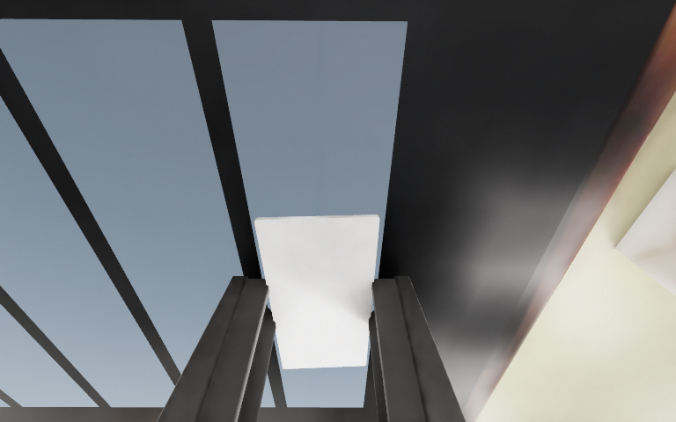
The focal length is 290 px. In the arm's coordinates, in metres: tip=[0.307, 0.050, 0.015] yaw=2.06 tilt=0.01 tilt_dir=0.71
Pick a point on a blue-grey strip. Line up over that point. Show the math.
Blue-grey strip: pixel (29, 385)
Spot straight below the gripper: (322, 290)
Error right in the picture ≈ -0.143 m
Error up in the picture ≈ -0.067 m
Picture right, in the arm's axes = (cos(yaw), sin(yaw)) = (cos(2.06), sin(2.06)) = (-0.470, 0.883)
Picture up, in the arm's axes = (-sin(yaw), cos(yaw)) = (-0.883, -0.470)
Move = error right × picture right + error up × picture up = -0.143 × (-0.470, 0.883) + (-0.067) × (-0.883, -0.470) = (0.126, -0.095) m
Target = tip + move = (0.307, 0.050) + (0.126, -0.095) = (0.433, -0.045) m
Distance to move = √(0.126² + (-0.095)²) = 0.158 m
Lined up before moving (within 0.02 m)? 0.158 ≥ 0.02, so no
